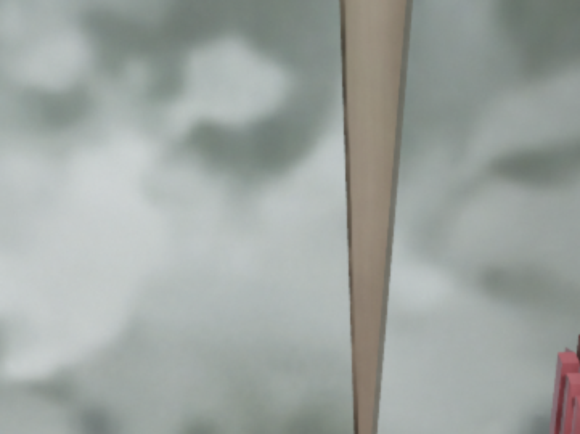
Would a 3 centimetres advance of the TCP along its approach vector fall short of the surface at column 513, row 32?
Yes.
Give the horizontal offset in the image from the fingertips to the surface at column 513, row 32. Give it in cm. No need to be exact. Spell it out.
Four centimetres right.
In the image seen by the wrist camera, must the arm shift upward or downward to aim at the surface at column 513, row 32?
Up.
